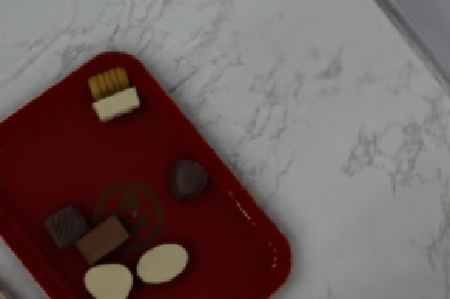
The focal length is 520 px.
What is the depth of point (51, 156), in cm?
42.3
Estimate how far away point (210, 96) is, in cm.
46.4
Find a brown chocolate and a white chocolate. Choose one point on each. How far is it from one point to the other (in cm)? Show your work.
Brown chocolate: pixel (97, 247), depth ≈ 40.0 cm
White chocolate: pixel (102, 281), depth ≈ 39.4 cm
Difference in the image plane ≈ 2.5 cm
Depth difference = 40.0 - 39.4 = 0.6 cm
Distance = √(difference in the image plane² + depth difference²) = √(2.5² + 0.6²) = 2.6 cm
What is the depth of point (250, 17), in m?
0.489
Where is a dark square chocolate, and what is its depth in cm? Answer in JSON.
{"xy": [62, 224], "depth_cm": 39.8}
